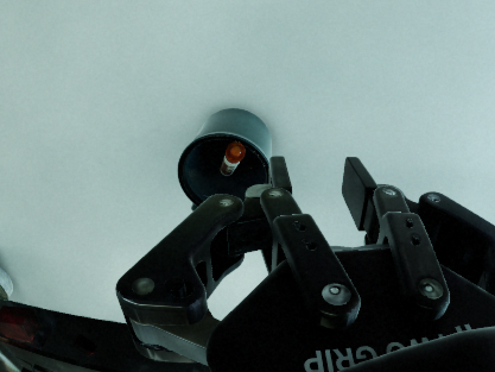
the spot at pixel column 171, row 218 lateral offset from jaws:
left 16 cm
forward reach from the fingertips to the spot at pixel column 171, row 218:
28 cm
gripper line to the spot at pixel column 171, row 218, vertical (wrist cam):
down 21 cm
fingers-to-spot at pixel column 289, row 6 vertical offset, gripper frame:
up 10 cm
